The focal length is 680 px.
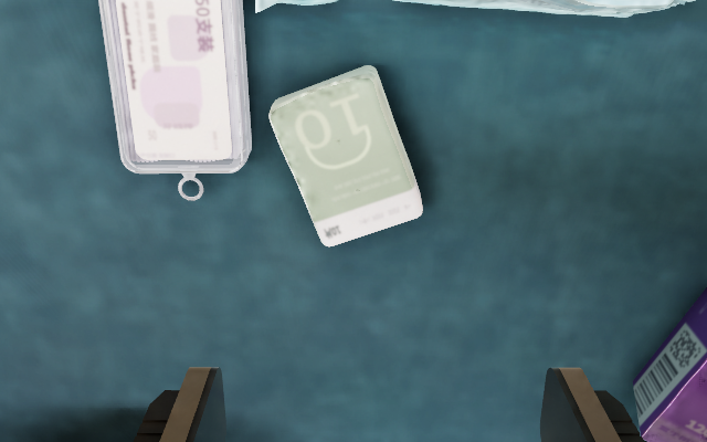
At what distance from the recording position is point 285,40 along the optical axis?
0.313 meters

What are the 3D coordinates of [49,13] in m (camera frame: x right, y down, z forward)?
(-0.138, -0.094, 0.310)

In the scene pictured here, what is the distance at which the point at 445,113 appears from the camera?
32.5 centimetres

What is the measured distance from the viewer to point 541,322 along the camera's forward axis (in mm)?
367

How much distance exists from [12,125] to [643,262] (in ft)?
1.060

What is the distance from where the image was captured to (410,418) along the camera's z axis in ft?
1.286

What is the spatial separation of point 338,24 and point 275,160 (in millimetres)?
72

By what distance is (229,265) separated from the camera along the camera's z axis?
357 mm

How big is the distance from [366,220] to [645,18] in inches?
6.14

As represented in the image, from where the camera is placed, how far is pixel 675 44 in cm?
31.2

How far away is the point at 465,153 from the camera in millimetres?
333

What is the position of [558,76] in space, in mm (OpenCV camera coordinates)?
(96, -67, 318)

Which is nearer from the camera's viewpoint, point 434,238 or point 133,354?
point 434,238

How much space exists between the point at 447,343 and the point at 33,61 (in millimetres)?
251

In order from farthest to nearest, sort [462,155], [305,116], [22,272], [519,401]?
[519,401]
[22,272]
[462,155]
[305,116]

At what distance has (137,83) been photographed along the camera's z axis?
0.296 meters

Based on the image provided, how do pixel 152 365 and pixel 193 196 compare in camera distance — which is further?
pixel 152 365
